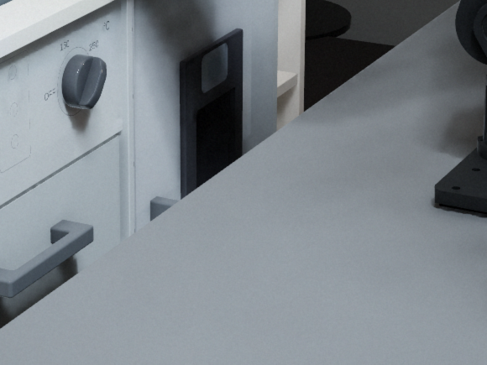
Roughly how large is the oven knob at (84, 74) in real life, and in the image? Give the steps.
True span ~ 4.0 cm
Edge pixels: (77, 108), (89, 55)
Span in pixels = sqrt((89 - 77)**2 + (108 - 55)**2) = 54 px
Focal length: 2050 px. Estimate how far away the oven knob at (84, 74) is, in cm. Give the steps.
Depth = focal length * true span / span in pixels = 2050 * 4.0 / 54 = 151.9 cm
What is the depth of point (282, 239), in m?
1.362
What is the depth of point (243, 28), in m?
1.767
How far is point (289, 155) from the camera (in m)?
1.513
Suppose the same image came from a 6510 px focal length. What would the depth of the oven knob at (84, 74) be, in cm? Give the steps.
Depth = focal length * true span / span in pixels = 6510 * 4.0 / 54 = 482.2 cm
